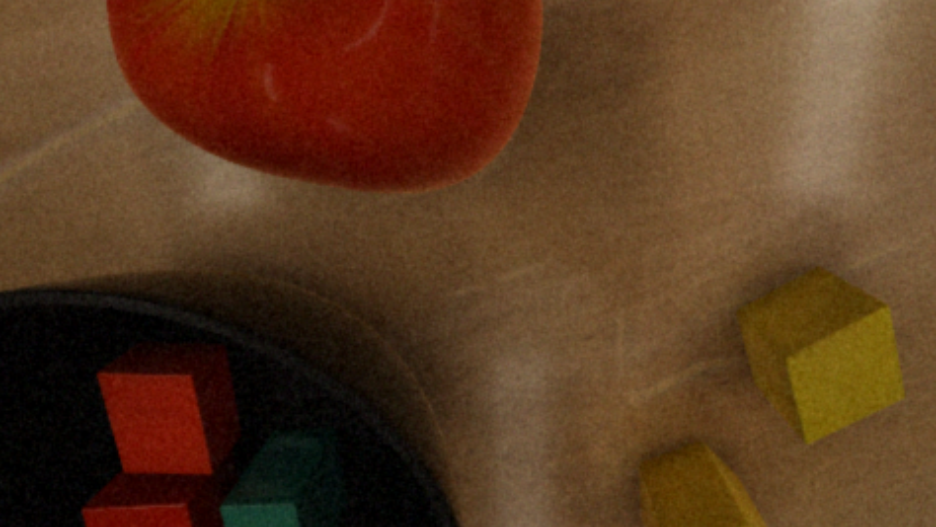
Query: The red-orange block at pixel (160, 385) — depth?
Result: 0.15 meters
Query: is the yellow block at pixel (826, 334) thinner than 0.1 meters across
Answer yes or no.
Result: Yes
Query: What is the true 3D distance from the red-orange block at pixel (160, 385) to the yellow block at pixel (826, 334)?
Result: 0.20 meters
